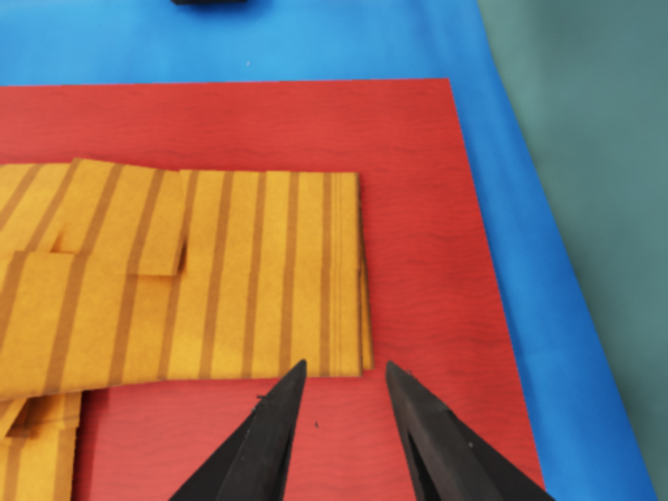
Which of pixel [170, 13] or pixel [342, 138] is the shorter distance from the camera?
(A) pixel [170, 13] (B) pixel [342, 138]
=> (B) pixel [342, 138]
Give the 3D distance separating pixel [170, 13] and pixel [45, 93].
(A) 225 mm (B) 407 mm
=> (A) 225 mm
I want to know how far pixel [606, 39] is from the camera.
(A) 166 mm (B) 237 mm
=> (B) 237 mm
Roughly how far is pixel [39, 333] from pixel [183, 499] in the actual scene?
(A) 294 mm (B) 561 mm (C) 154 mm (D) 80 mm
=> (C) 154 mm
Compute the depth of pixel [183, 499] in camera coordinates.
(A) 27 mm (B) 54 mm
=> (B) 54 mm
Pixel [45, 93] further away than pixel [39, 333]?
(A) No (B) Yes
=> (B) Yes
I want to know how far pixel [154, 313] is from pixel [342, 138].
(A) 68 mm (B) 194 mm (C) 115 mm (D) 328 mm
=> (B) 194 mm
